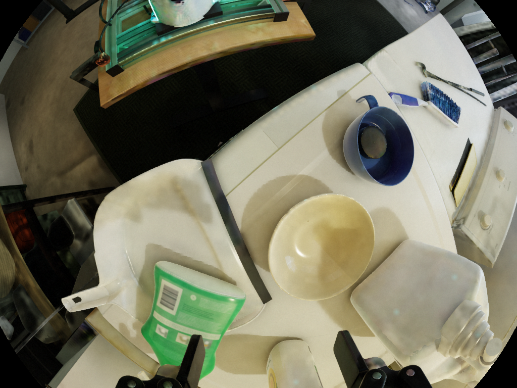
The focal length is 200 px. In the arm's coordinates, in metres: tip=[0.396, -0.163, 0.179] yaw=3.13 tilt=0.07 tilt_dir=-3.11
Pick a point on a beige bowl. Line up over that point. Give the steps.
Beige bowl: pixel (311, 268)
Spot straight below the gripper: (256, 251)
Gap right in the image ≈ 0.079 m
Gap up in the image ≈ -0.027 m
Image right, in the arm's axes = (cos(yaw), sin(yaw)) = (cos(3.13), sin(3.13)) = (-1.000, 0.012)
Image up, in the arm's axes = (-sin(yaw), cos(yaw)) = (-0.012, -1.000)
Move = gap right * image right + gap up * image up = 0.079 * (-1.000, 0.012) + (-0.027) * (-0.012, -1.000) = (-0.079, 0.028) m
New position = tip + move = (0.396, -0.163) + (-0.079, 0.028) = (0.317, -0.135) m
Distance to move = sqrt((-0.079)^2 + 0.028^2) = 0.084 m
Lined up before moving (within 0.02 m)? 0.084 >= 0.02, so no
